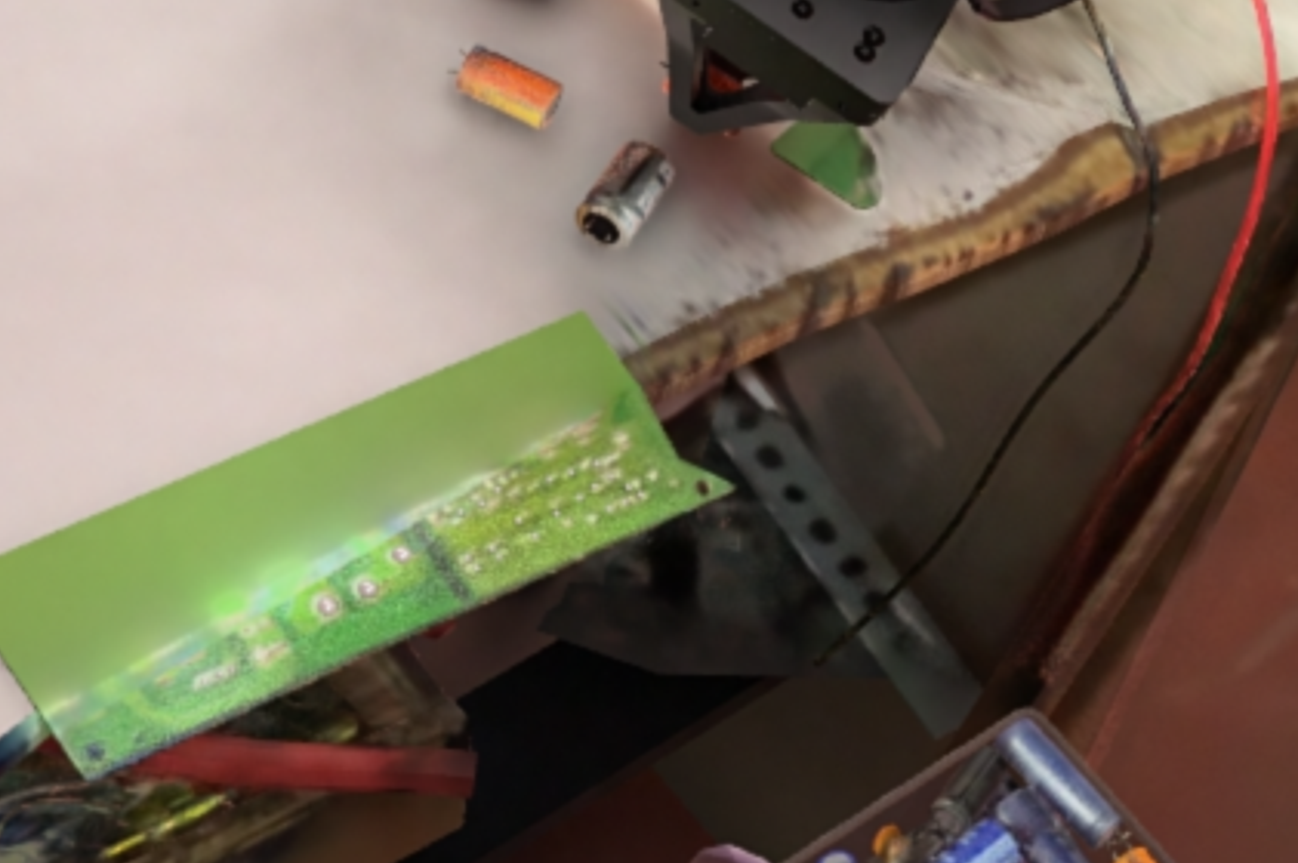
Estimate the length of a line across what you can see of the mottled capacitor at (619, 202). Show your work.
True span ≈ 3.1 cm
Edge pixels: (592, 241), (657, 148)
Span in pixels = √((657 − 592)² + (241 − 148)²) = 113 px
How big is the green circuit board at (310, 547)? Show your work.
True span ≈ 17.9 cm
Edge pixels: (17, 680), (644, 396)
Span in pixels = √((644 − 17)² + (680 − 396)²) = 688 px
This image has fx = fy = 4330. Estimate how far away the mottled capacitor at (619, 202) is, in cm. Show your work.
Depth = focal length × true span ÷ span in pixels = 4330 × 3.1 ÷ 113 = 118.8 cm
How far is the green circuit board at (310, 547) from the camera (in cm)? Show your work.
Depth = focal length × true span ÷ span in pixels = 4330 × 17.9 ÷ 688 = 112.7 cm
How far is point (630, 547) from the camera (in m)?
1.720
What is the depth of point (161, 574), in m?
1.059
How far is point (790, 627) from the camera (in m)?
1.723
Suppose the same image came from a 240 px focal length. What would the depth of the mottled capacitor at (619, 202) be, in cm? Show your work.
Depth = focal length × true span ÷ span in pixels = 240 × 3.1 ÷ 113 = 6.6 cm
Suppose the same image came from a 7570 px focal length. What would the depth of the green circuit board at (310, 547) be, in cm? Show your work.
Depth = focal length × true span ÷ span in pixels = 7570 × 17.9 ÷ 688 = 197.0 cm
